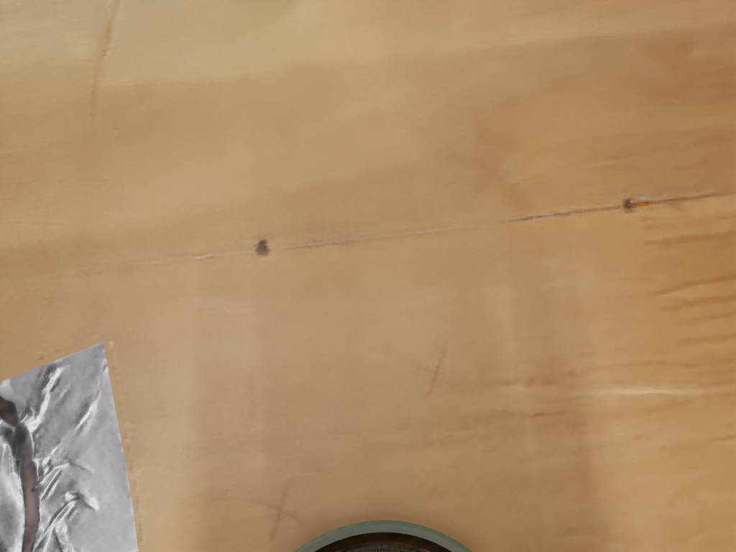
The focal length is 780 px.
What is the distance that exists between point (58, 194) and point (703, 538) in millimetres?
251

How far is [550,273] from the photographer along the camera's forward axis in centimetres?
27.5

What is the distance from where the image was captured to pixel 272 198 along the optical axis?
0.289m

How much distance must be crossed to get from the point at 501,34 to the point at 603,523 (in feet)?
0.632

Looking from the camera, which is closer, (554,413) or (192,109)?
(554,413)

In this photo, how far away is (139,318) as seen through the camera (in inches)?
10.64

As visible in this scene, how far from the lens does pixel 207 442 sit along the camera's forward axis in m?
0.253

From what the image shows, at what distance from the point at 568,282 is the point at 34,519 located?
0.630 feet

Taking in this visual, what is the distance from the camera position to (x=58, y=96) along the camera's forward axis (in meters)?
0.308

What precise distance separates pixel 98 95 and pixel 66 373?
114mm

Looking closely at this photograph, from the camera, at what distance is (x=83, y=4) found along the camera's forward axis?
327 mm

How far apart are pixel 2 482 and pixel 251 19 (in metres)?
0.200

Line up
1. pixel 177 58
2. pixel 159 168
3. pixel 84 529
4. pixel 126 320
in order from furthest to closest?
pixel 177 58 → pixel 159 168 → pixel 126 320 → pixel 84 529

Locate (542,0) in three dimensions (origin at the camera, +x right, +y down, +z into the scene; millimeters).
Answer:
(73, -115, 325)

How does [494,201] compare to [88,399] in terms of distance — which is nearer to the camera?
[88,399]

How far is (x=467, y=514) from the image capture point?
0.243 meters

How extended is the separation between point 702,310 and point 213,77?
204mm

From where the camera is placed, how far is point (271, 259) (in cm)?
27.8

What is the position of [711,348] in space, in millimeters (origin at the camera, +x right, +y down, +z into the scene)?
(116, 25, 263)

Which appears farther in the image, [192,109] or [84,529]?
[192,109]

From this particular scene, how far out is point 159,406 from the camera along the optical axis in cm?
25.8

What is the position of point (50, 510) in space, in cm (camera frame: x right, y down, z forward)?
(-10.0, 7.4, 24.4)

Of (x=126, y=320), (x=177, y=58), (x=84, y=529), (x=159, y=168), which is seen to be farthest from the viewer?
(x=177, y=58)
